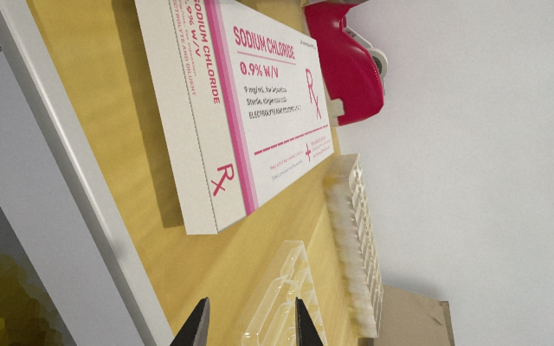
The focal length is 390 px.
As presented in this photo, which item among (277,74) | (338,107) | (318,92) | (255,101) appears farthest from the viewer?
(338,107)

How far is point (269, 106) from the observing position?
0.749ft

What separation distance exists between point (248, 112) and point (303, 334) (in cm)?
13.6

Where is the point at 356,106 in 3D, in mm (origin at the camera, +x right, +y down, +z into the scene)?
(89, -74, 437)

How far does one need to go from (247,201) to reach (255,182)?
15mm

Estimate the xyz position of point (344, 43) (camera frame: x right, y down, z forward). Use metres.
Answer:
(0.071, -0.137, 0.412)

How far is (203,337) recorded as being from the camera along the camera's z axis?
3.58 inches

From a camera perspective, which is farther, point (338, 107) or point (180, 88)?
point (338, 107)

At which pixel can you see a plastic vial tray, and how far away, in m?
(356, 267), 0.435 m

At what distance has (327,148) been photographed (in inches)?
13.88

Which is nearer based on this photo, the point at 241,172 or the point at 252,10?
the point at 241,172

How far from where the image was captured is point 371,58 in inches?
16.39

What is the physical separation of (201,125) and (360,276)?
0.333 m

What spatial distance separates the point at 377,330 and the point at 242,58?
390 mm

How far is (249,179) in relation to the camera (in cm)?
19.1

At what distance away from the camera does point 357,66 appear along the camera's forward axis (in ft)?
1.369

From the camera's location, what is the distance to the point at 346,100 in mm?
436

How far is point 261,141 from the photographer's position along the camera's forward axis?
0.693 feet
